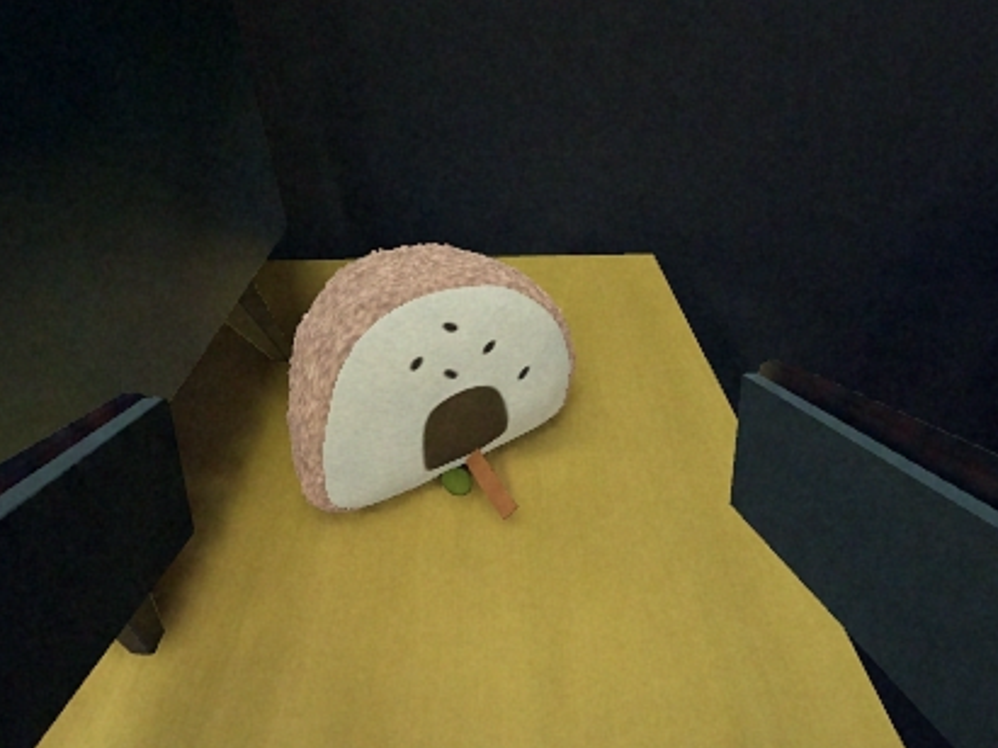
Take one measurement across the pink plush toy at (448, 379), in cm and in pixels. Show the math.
Actual span ≈ 20.2 cm
Opposite edges: (289, 373), (570, 385)
Span in pixels = √((570 - 289)² + (385 - 373)²) = 281 px
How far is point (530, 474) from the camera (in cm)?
39.0
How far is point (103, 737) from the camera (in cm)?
27.3
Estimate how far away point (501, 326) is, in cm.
36.2
